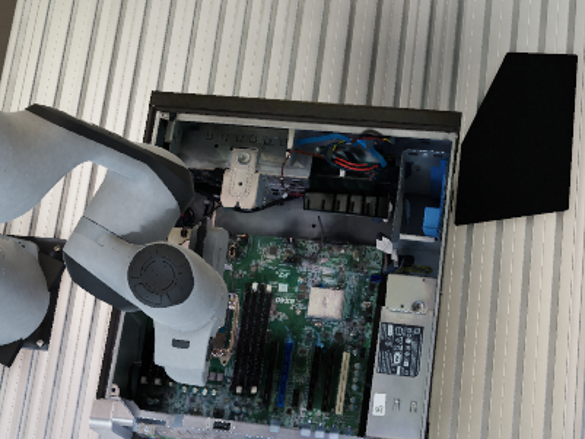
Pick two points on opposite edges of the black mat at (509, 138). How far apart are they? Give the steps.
Actual size ≈ 14.9 cm
Endpoints: (465, 136), (573, 143)
Size in the image = √((573 - 465)² + (143 - 136)²) = 108 px
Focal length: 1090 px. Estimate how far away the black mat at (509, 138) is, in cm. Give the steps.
Distance = focal length · actual size / size in the image = 1090 · 14.9 / 108 = 150.4 cm
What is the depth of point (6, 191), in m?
1.01
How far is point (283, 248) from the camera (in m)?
1.54
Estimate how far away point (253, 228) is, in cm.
156.9
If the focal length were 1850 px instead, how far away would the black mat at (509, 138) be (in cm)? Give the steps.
Distance = focal length · actual size / size in the image = 1850 · 14.9 / 108 = 255.2 cm
